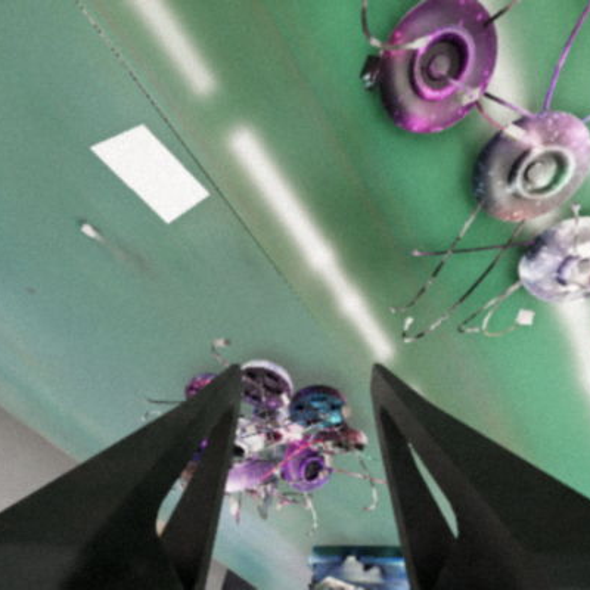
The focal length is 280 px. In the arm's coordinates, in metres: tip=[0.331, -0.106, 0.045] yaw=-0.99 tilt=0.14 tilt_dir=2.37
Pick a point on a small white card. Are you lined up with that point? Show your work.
Small white card: at (152, 161)
Going straight down, the gripper lands at: (321, 296)
Gap right in the picture ~ -0.089 m
Gap up in the picture ~ 0.075 m
Picture right, in the arm's axes = (cos(yaw), sin(yaw)) = (cos(-0.99), sin(-0.99)) = (0.549, -0.836)
Picture up, in the arm's axes = (-sin(yaw), cos(yaw)) = (0.836, 0.549)
Move = gap right * picture right + gap up * picture up = -0.089 * (0.549, -0.836) + 0.075 * (0.836, 0.549) = (0.014, 0.116) m
Goal = tip + move = (0.331, -0.106) + (0.014, 0.116) = (0.345, 0.010) m
Length of the move = sqrt(0.014**2 + 0.116**2) = 0.117 m
Lined up (within 0.02 m)? 0.117 >= 0.02, so no
